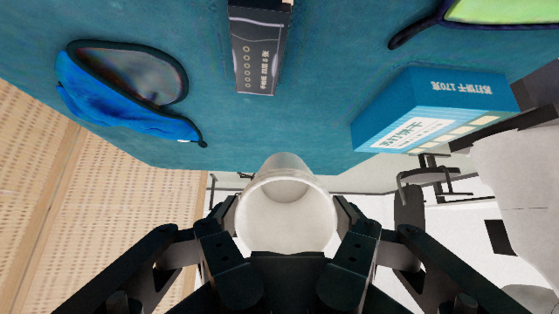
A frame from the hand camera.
Sideways, where's the blue cookie box at (x=416, y=97) compared to the fingertips? Answer in a sentence.
The side offset from the fingertips to the blue cookie box at (x=416, y=97) works out to 15 centimetres to the right.
How far ahead along the tool axis is the small black box at (x=266, y=24) from the TCP? Answer in a sentence.
Projected onto the approach axis, the distance from the fingertips to the small black box at (x=266, y=24) comes to 5 centimetres.
Up or down, and how much, to bring the fingers in line with the small black box at (x=266, y=24) in the wrist camera picture? Answer in a sentence.
The up/down offset of the small black box at (x=266, y=24) from the tool axis, in the tool frame, is 15 centimetres up.
For alignment with the small black box at (x=266, y=24), is a left correction of the hand required?
Yep
Where does point (x=427, y=87) sit laterally compared with the fingertips? Answer in a sentence.
Taken left-right from the claw, point (x=427, y=87) is located 17 centimetres to the right.
Along the direction of approach, how far does the blue cookie box at (x=416, y=97) lie ahead of the tips? Answer in a sentence.
In the gripper's forward direction, the gap from the tips to the blue cookie box at (x=416, y=97) measures 10 centimetres.
sideways move needed to align with point (x=455, y=128)? Answer in a sentence.
The off-center distance of point (x=455, y=128) from the gripper centerline is 24 centimetres to the right.
Compute the up-down displacement of the blue cookie box at (x=416, y=97) from the gripper's pointing axis in the gripper frame. Answer in a sentence.
The up/down offset of the blue cookie box at (x=416, y=97) from the tool axis, in the tool frame, is 9 centimetres up.
